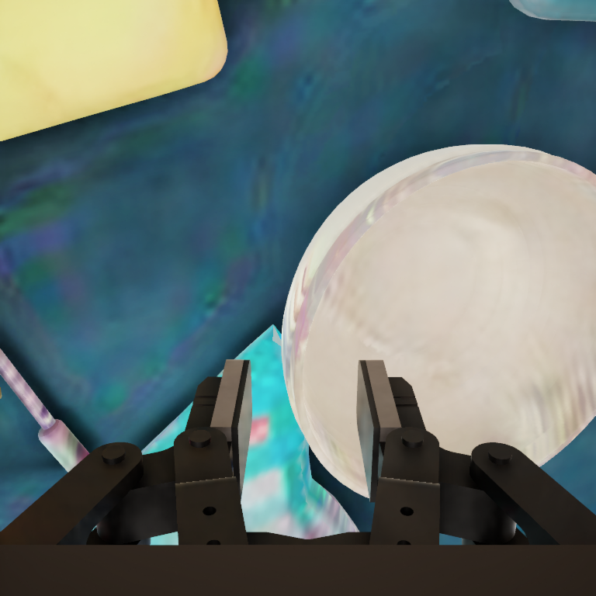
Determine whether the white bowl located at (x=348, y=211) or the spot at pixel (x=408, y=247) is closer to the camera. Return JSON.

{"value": "white bowl located at (x=348, y=211)"}

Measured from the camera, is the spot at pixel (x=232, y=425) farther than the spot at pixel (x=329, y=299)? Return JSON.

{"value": false}

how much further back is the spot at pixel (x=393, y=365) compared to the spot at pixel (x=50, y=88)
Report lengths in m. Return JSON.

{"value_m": 0.08}

